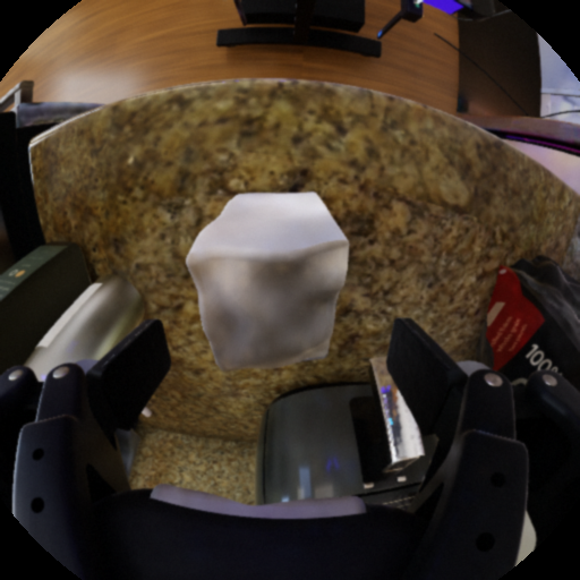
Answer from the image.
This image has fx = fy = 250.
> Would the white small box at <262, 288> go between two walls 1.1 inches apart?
No.
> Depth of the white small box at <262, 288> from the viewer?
Depth: 4 inches.
